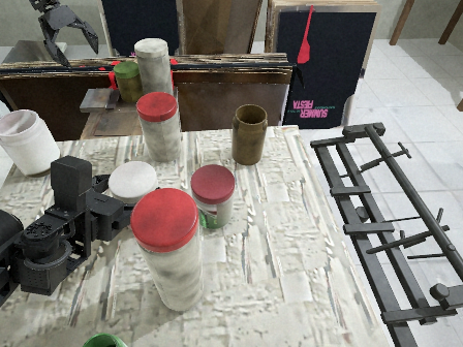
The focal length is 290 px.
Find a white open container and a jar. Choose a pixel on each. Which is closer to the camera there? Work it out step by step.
White open container: at (23, 127), depth ~ 74.4 cm
Jar: at (176, 231), depth ~ 36.5 cm
Compare the depths: 36.5 < 74.4
Closer: jar
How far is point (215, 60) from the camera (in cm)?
116.8
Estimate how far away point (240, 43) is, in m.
2.11
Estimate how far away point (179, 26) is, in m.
2.34
